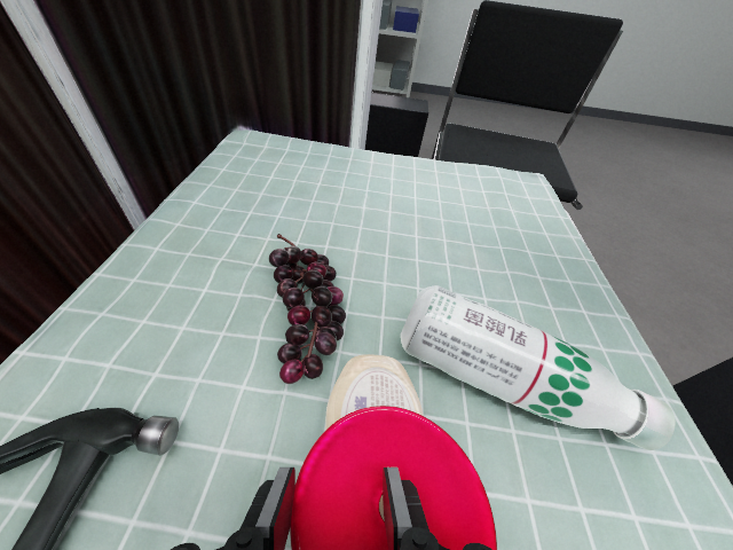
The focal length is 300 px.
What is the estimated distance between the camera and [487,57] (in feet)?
3.93

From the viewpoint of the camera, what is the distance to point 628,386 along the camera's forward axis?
11.89 inches

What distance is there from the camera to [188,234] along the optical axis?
374 mm

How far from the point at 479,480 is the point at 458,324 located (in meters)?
0.11

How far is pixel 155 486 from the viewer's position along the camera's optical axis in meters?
0.21

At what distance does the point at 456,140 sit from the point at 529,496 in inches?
49.56

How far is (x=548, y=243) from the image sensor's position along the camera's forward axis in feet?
1.46

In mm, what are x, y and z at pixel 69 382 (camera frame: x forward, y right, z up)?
(242, -247, -88)

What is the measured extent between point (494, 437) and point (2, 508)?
1.145 ft

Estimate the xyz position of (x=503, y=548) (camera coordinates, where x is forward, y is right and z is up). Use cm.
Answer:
(20.9, 9.1, -18.4)

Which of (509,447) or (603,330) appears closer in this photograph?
(509,447)

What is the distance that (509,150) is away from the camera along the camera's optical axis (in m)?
1.23

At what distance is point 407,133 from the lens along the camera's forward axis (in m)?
1.70

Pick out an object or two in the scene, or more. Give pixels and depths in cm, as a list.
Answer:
- dark red grapes (294, 369): 25.6 cm
- white bottle (543, 370): 23.4 cm

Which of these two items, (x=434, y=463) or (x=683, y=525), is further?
(x=683, y=525)

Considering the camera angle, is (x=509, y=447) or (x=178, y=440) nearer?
(x=178, y=440)

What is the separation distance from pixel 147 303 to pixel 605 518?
430 millimetres

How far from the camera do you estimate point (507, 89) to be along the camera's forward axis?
125.4 cm
